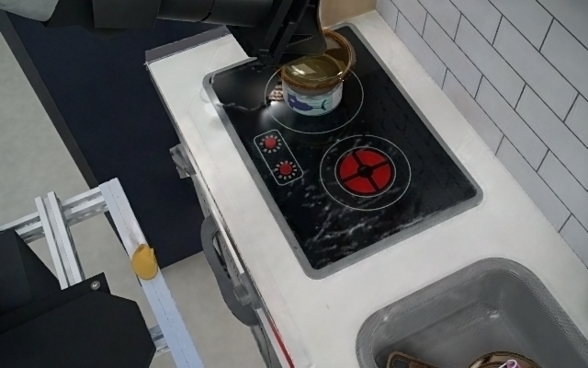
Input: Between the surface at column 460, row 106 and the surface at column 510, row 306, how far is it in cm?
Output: 21.2
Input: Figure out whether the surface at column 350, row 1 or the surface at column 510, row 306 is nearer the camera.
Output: surface at column 510, row 306
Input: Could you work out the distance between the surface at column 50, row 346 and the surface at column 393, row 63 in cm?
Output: 45.8
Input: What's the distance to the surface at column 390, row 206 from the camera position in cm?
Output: 59.6
